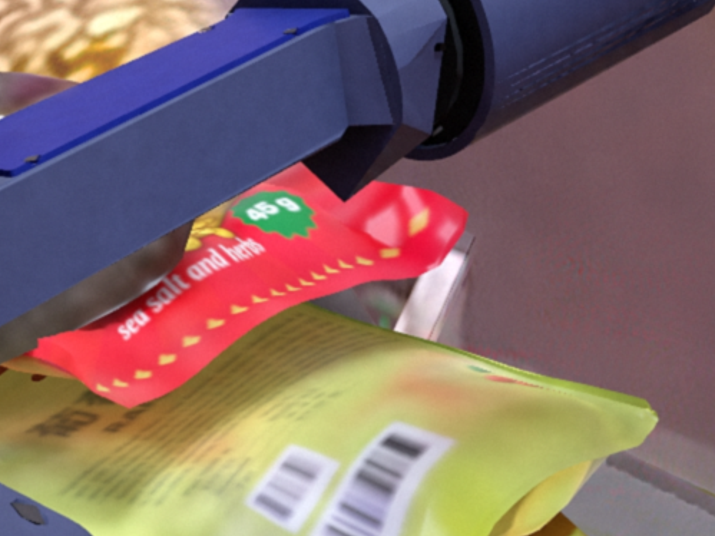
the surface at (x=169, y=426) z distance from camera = 28.1 inches
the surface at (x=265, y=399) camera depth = 27.9 inches
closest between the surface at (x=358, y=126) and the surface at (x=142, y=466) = the surface at (x=358, y=126)
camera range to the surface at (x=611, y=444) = 26.9 inches
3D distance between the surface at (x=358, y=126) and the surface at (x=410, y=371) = 8.3 inches
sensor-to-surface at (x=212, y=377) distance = 29.0 inches
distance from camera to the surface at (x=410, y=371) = 27.9 inches
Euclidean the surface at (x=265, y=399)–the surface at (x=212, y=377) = 1.4 inches
